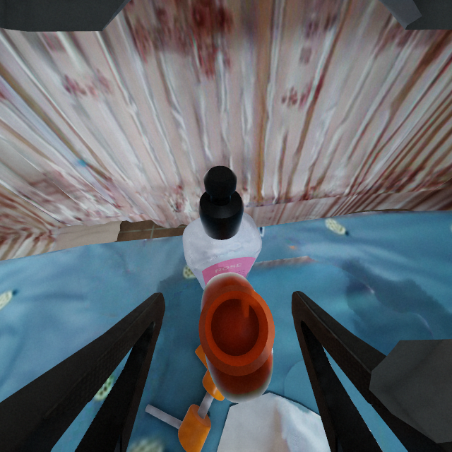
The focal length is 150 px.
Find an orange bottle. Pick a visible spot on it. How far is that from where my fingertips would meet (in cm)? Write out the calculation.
Where the fingertips would meet: pixel (227, 299), depth ≈ 9.7 cm
Orange bottle: pixel (234, 345), depth ≈ 6.0 cm
Ahead = object depth - fingertip depth = 6.0 - 9.7 = -3.7 cm
Right of the fingertips ≈ 0.2 cm
Down from the fingertips ≈ 0.1 cm
Straight-line distance = √(ahead² + right² + down²) = √((-3.7)² + 0.2² + 0.1²) = 3.7 cm
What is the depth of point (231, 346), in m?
0.060
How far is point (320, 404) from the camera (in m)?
0.068
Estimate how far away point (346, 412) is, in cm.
6.4
